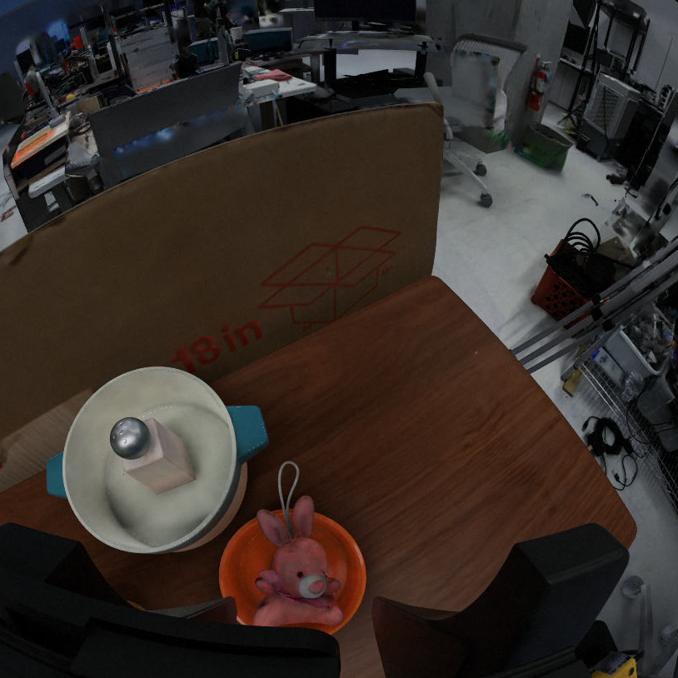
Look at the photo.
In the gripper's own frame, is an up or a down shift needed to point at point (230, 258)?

Up.

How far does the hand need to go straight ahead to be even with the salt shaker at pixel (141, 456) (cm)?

Approx. 6.9 cm.

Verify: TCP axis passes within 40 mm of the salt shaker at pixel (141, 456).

Nope.

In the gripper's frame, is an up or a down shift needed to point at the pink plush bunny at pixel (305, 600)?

Down.

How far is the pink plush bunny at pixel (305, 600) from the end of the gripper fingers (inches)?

Approx. 2.4 in.

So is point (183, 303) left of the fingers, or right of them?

Left.

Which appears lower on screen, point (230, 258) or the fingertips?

The fingertips.

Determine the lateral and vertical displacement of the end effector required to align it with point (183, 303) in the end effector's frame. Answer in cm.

Left by 9.6 cm / up by 11.9 cm.

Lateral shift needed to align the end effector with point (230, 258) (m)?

Left by 0.058 m.

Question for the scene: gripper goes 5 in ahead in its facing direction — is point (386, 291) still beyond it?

Yep.

